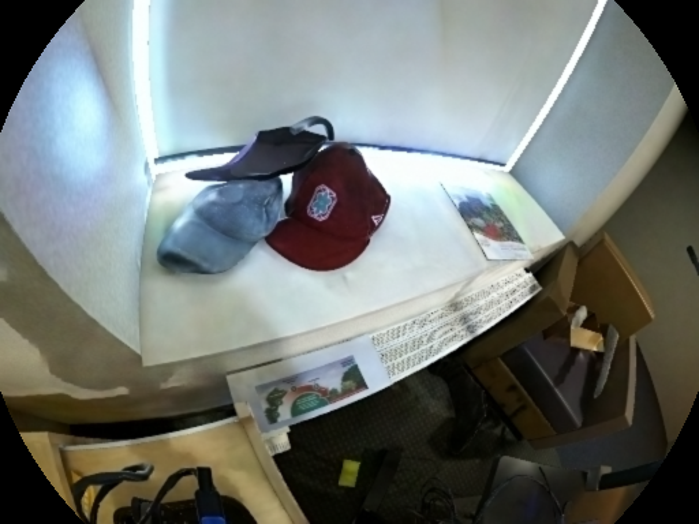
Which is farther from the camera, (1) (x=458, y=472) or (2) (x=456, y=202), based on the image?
(1) (x=458, y=472)

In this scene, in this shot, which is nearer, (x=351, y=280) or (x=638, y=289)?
(x=351, y=280)

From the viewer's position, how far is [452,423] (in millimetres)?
1000

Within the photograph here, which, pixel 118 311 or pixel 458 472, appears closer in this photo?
pixel 118 311

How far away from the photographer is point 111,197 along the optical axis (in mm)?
214

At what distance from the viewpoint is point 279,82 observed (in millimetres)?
399

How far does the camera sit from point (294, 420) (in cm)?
38.9

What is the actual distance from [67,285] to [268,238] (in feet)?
0.99

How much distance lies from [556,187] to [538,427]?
1.10 meters

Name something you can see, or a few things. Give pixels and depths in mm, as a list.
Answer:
- carton [576,318]: 749 mm
- black cap [296,149]: 467 mm
- blue-grey cap [240,220]: 360 mm
- dark red cap [333,229]: 418 mm
- yellow sponge [348,467]: 784 mm
- printed paper [471,201]: 661 mm

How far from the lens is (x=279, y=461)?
753 millimetres

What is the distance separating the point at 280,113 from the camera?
458 millimetres

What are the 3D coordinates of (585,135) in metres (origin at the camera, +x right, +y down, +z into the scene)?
(0.907, -0.486, 0.602)

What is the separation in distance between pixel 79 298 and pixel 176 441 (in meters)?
0.25

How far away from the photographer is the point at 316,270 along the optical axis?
15.26 inches

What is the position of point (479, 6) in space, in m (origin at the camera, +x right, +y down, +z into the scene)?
(0.305, -0.598, 0.325)

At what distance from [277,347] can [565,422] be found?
1.23 meters

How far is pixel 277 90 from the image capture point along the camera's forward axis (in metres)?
0.41
